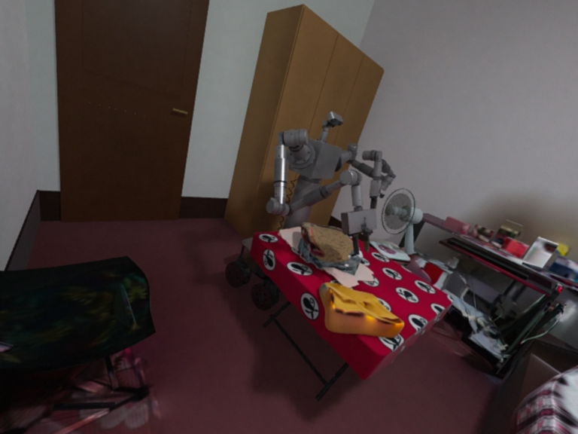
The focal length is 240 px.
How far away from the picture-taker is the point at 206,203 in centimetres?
255.9

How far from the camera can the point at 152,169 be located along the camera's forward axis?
206.7 cm

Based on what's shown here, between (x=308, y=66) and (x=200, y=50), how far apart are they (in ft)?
2.839

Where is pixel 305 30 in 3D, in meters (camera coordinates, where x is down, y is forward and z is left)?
(-1.430, 1.869, -0.124)

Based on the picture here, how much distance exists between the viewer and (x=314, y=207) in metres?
2.881

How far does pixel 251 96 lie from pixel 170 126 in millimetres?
803

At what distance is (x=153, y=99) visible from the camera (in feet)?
6.137

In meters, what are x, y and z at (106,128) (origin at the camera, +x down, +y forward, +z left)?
(-0.642, 1.766, 1.324)

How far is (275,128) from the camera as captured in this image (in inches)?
82.05

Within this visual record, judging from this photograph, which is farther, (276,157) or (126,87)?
(126,87)

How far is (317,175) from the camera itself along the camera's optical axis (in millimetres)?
1512

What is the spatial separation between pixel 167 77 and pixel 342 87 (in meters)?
1.528

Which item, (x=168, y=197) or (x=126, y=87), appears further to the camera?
(x=168, y=197)

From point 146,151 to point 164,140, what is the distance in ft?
0.556

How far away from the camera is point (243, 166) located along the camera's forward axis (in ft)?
8.001

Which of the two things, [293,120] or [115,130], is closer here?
[115,130]

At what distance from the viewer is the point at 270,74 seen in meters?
2.094
